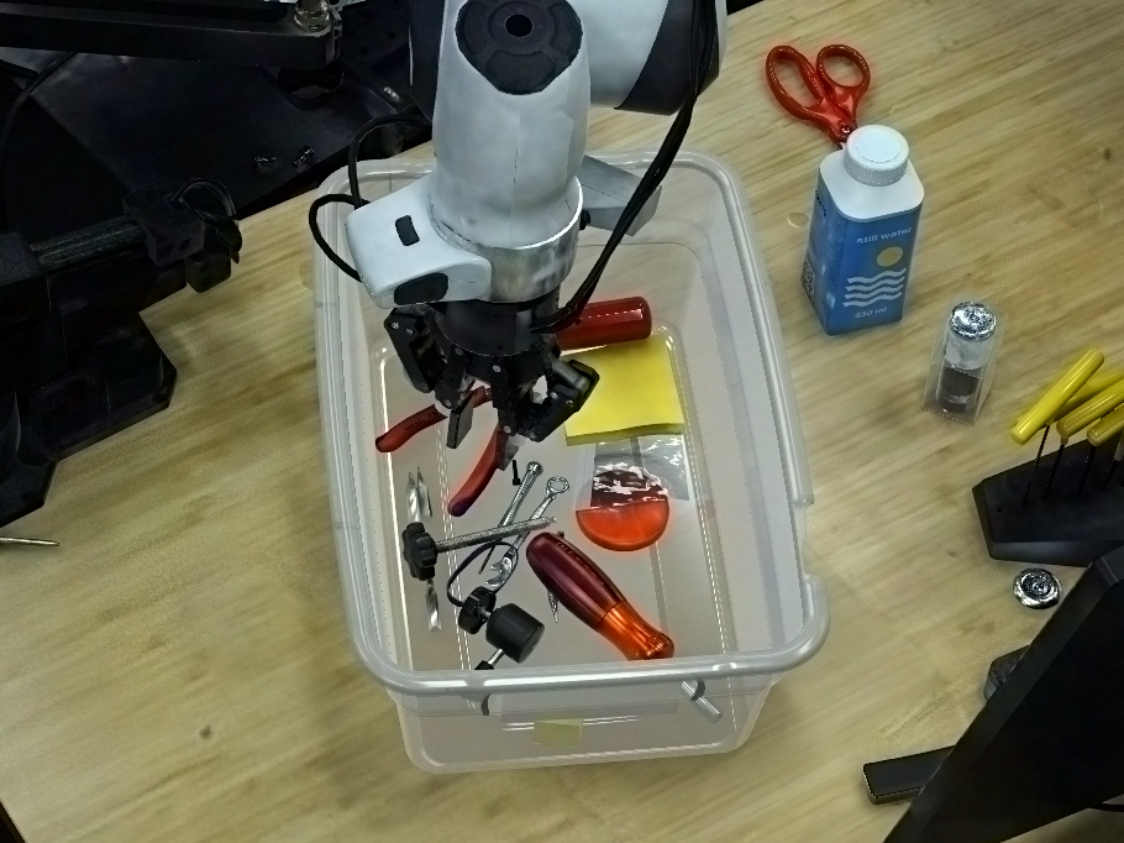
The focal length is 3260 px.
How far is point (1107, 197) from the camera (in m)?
2.238
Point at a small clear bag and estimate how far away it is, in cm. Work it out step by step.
Location: (610, 466)
Edge pixels: (575, 475), (685, 464)
Apparent size = √((685 - 575)² + (475 - 464)²) = 111 px
Real size ≈ 7.1 cm
Depth = focal length × real size / apparent size = 3260 × 7.1 / 111 = 208.5 cm
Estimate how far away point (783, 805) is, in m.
1.923
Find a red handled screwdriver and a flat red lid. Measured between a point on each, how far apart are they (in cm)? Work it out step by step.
Red handled screwdriver: at (584, 587), depth ≈ 196.7 cm
Flat red lid: at (647, 517), depth ≈ 203.0 cm
Difference across the image ≈ 5.7 cm
Depth difference = 203.0 - 196.7 = 6.3 cm
Distance = √(difference across the image² + depth difference²) = √(5.7² + 6.3²) = 8.5 cm
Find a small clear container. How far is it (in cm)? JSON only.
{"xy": [961, 355], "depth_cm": 205.8}
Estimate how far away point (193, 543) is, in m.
2.013
